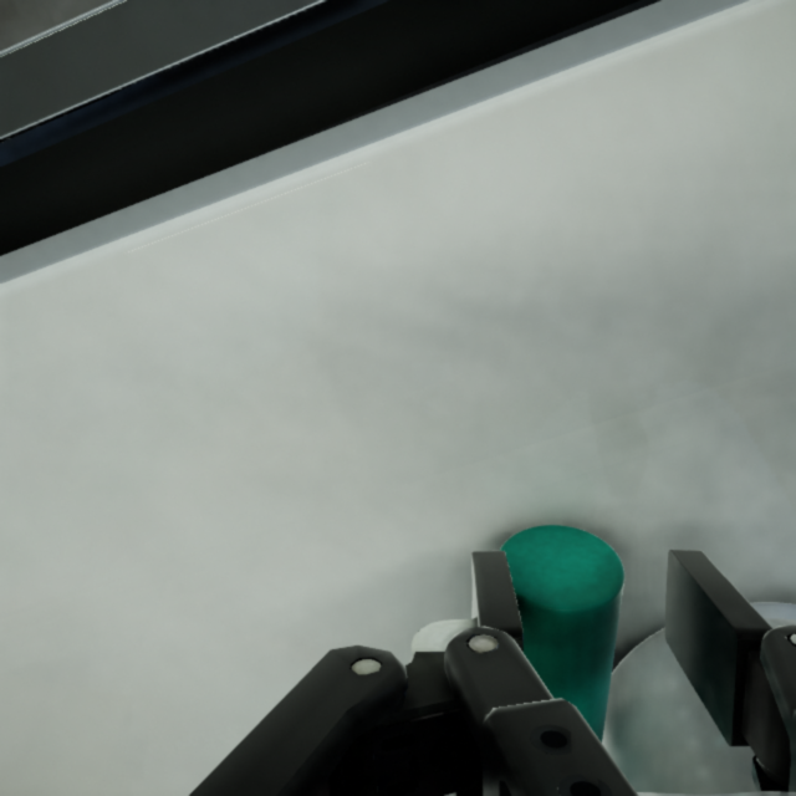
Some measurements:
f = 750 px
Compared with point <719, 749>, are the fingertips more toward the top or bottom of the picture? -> The fingertips are nearer the top of the picture than point <719, 749>.
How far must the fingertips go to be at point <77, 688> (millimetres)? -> 146mm away.
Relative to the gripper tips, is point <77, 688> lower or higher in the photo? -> Point <77, 688> is lower in the photo.
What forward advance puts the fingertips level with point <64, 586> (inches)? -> 0.9in forward.
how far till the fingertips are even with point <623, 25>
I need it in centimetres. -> Something like 0.9cm.
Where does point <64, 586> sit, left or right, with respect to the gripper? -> For point <64, 586>, it's left.
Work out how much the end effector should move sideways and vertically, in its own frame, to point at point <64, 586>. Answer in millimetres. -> The gripper should go 127mm left and 13mm down.
